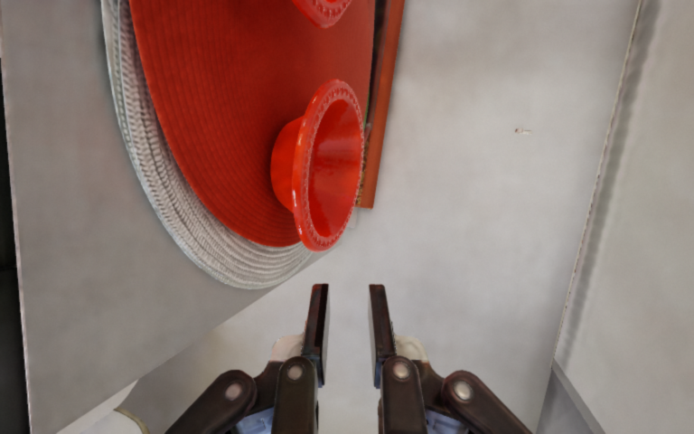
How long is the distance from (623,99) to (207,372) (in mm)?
967

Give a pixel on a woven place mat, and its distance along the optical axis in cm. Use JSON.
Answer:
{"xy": [116, 79], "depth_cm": 13.3}

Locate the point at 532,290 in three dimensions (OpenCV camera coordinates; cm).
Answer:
(30.9, 12.2, 48.1)

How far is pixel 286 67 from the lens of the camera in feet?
0.799

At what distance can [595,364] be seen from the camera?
363mm

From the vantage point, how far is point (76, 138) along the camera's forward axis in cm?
12.6

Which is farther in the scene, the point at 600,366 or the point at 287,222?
the point at 600,366

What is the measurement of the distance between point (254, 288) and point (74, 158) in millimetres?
180

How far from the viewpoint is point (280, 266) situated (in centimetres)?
31.4

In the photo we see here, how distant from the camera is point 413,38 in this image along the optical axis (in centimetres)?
50.8

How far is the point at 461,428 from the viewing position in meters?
0.089

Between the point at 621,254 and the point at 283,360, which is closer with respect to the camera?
the point at 283,360

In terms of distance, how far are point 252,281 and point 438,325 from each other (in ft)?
1.291

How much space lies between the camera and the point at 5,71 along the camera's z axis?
0.337ft

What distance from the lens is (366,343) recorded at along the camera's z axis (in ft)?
1.898

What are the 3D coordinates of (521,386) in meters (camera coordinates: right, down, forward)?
(0.300, 0.291, 0.497)

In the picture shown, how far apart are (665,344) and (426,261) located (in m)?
0.305

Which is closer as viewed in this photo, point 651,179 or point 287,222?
point 287,222
